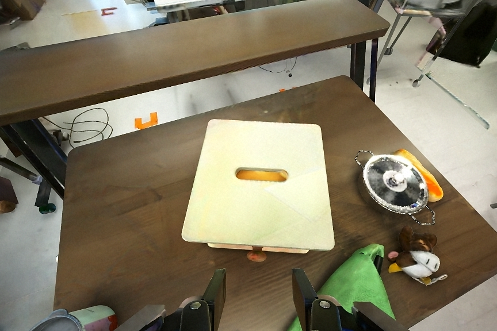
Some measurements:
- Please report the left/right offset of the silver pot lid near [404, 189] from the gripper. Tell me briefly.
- 8.9 in right.
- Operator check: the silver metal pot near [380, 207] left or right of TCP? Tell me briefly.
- Right for the silver metal pot near [380, 207].
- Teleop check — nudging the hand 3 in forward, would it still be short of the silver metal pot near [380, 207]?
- yes
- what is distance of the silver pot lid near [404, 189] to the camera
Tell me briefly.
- 11.2 in.
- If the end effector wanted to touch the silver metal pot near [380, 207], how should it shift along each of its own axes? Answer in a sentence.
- It's 7.4 in right, 1.2 in up and 6.0 in forward in the gripper's frame.
